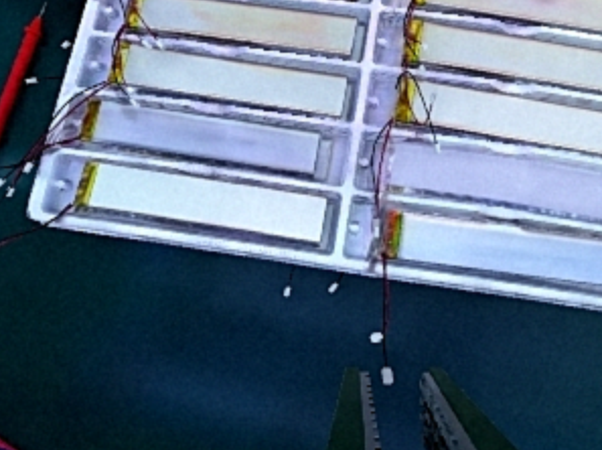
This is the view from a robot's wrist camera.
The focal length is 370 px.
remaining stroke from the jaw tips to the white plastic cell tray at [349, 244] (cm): 6.5
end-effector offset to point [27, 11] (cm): 21.8 to the left, then 19.8 up, then 9.7 forward
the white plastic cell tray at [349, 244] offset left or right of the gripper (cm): 1.4 to the left
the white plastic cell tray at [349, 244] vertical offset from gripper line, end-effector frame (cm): 5.2 up
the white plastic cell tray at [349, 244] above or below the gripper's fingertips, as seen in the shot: above
